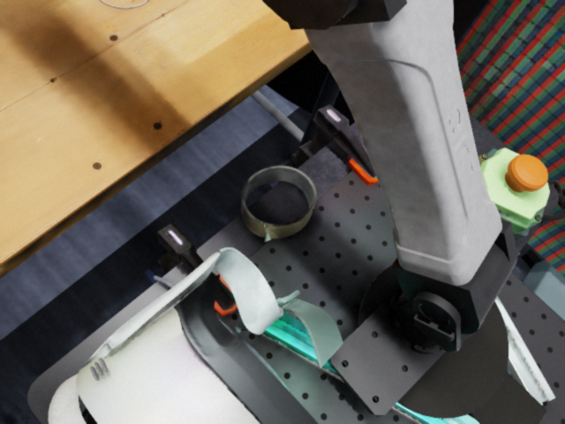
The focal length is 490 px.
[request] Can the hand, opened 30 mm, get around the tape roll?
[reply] No.
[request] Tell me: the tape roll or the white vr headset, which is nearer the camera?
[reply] The white vr headset.
